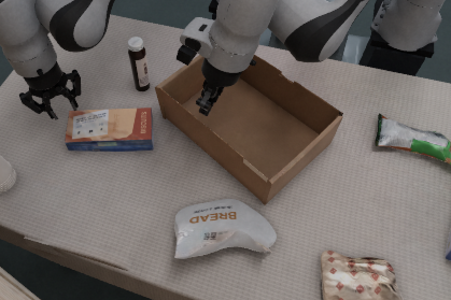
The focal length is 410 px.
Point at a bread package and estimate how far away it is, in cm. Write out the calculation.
Location: (245, 227)
Endpoints: (175, 231), (270, 224)
Size in pixels = √((270 - 175)² + (231 - 224)²) = 95 px
Physical size ≈ 20.3 cm
Distance = focal length · physical size / size in pixels = 410 · 20.3 / 95 = 87.6 cm
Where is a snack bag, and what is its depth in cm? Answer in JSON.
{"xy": [439, 150], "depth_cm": 94.3}
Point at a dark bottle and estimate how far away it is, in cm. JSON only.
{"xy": [137, 58], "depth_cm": 100.5}
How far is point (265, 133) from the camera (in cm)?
102.0
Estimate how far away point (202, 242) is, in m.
0.785
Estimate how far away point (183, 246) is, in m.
0.777
